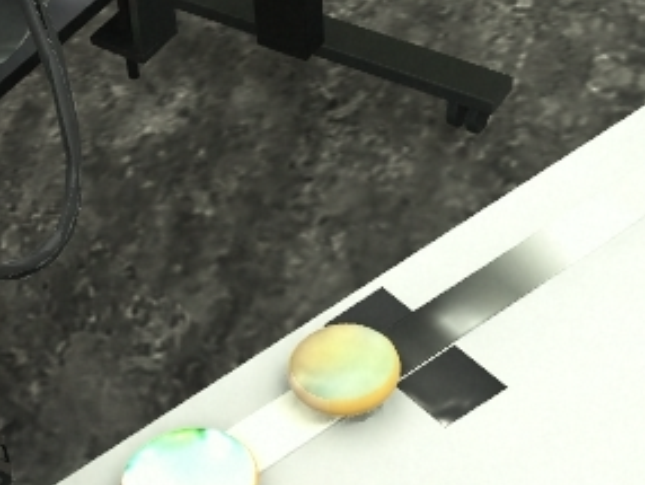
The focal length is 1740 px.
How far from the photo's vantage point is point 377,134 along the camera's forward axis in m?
2.364

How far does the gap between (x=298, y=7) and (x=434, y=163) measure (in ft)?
0.888

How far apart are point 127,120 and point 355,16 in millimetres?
385

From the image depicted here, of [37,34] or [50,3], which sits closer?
[37,34]

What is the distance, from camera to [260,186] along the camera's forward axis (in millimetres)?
2296

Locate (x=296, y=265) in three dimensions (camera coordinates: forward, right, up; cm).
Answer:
(218.8, -3.2, -2.8)

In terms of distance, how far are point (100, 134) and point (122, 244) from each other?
22.1 centimetres

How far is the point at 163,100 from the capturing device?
243.0 centimetres

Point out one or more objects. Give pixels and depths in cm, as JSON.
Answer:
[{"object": "iridescent white disc", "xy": [213, 481], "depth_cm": 92.9}]

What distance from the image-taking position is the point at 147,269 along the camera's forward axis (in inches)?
86.29

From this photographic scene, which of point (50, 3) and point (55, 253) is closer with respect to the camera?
point (55, 253)

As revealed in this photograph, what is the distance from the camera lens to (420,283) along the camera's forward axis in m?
1.047

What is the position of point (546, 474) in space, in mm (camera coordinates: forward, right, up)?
(939, 121, -126)

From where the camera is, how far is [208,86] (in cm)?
244.9

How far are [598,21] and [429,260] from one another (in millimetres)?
1544

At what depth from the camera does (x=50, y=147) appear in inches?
93.15

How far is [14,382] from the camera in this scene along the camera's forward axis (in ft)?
6.775
